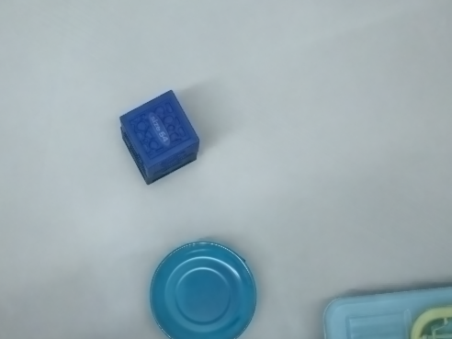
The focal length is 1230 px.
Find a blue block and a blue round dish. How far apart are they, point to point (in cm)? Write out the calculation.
Blue block: at (163, 135), depth ≈ 109.3 cm
Blue round dish: at (203, 303), depth ≈ 112.6 cm
Offset across the image ≈ 15.8 cm
Depth offset = 112.6 − 109.3 = 3.3 cm
Straight-line distance = √(offset across the image² + depth offset²) = √(15.8² + 3.3²) = 16.1 cm
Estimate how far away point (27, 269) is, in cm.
117.4
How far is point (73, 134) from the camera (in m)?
1.201
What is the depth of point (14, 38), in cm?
121.9
